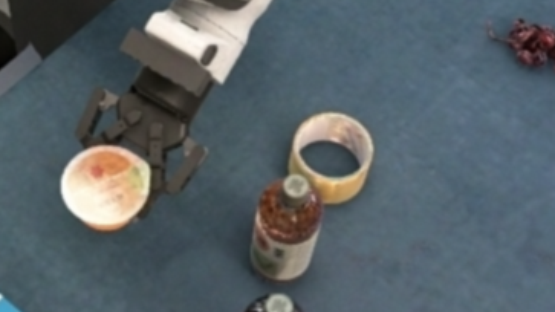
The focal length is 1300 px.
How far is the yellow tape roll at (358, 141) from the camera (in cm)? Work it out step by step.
Physical size ≈ 8.6 cm
Opposite edges: (292, 145), (366, 170)
Apparent size = √((366 - 292)² + (170 - 145)²) = 78 px
Depth = focal length × physical size / apparent size = 1300 × 8.6 / 78 = 143.3 cm
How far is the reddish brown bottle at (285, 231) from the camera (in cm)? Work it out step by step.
Physical size ≈ 6.7 cm
Opposite edges: (255, 224), (316, 239)
Apparent size = √((316 - 255)² + (239 - 224)²) = 63 px
Depth = focal length × physical size / apparent size = 1300 × 6.7 / 63 = 138.3 cm
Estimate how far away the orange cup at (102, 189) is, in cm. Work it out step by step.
Physical size ≈ 9.0 cm
Opposite edges: (82, 220), (128, 150)
Apparent size = √((128 - 82)² + (220 - 150)²) = 84 px
Depth = focal length × physical size / apparent size = 1300 × 9.0 / 84 = 139.3 cm
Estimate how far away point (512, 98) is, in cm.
153.9
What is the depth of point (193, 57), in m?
1.27
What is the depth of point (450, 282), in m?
1.44
